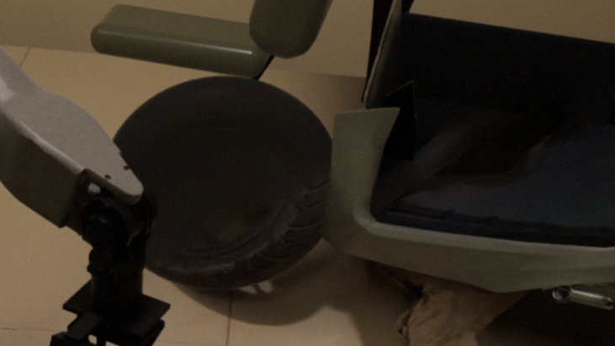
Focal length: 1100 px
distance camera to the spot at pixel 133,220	114 cm.
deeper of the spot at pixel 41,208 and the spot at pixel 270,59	The spot at pixel 270,59.
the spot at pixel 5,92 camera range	117 cm.
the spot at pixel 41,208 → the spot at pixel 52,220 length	2 cm.
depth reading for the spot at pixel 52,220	117 cm.
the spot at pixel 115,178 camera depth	114 cm.
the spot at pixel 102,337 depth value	121 cm.
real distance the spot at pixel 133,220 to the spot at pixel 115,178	5 cm.
